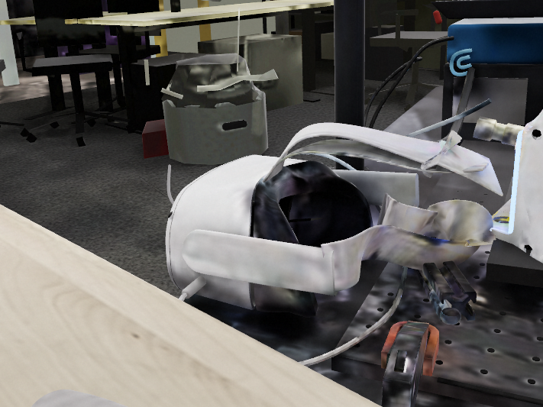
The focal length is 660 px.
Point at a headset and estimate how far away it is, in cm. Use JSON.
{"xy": [262, 260], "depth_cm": 43.0}
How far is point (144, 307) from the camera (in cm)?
25.9
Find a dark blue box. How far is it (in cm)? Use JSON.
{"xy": [508, 42], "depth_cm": 82.5}
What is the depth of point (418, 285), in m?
0.493
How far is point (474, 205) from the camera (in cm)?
48.8
